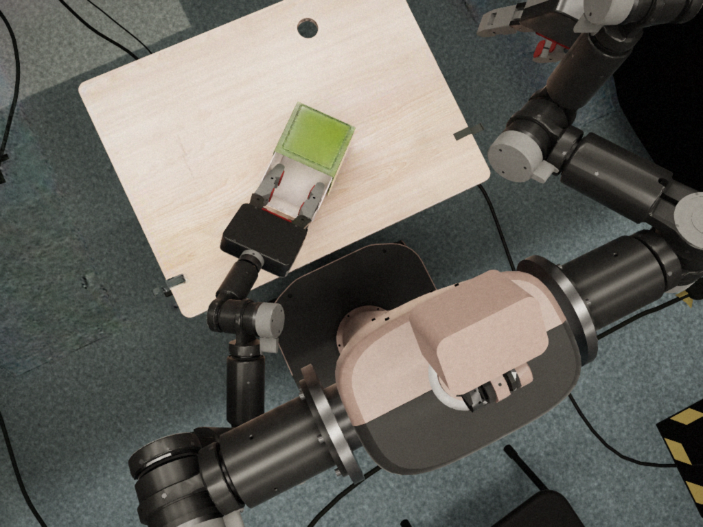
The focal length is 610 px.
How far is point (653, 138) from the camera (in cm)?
210.0
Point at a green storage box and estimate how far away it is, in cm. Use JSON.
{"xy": [329, 149], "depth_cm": 131.0}
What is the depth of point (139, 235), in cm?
198.9
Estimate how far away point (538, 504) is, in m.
1.58
